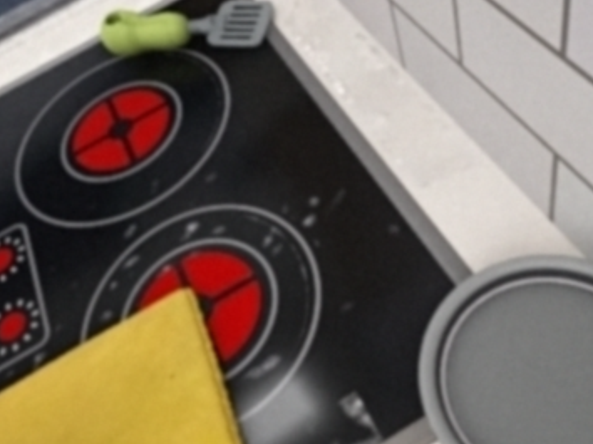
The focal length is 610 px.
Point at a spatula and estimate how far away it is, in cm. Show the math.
Position in the image: (158, 30)
Edges: (100, 33), (269, 21)
Span in pixels = sqrt((269 - 100)**2 + (33 - 21)**2) = 169 px
Real span ~ 8.6 cm
Depth = focal length * real span / span in pixels = 610 * 8.6 / 169 = 31.0 cm
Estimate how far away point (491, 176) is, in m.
0.231
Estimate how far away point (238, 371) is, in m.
0.212
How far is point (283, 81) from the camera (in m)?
0.286
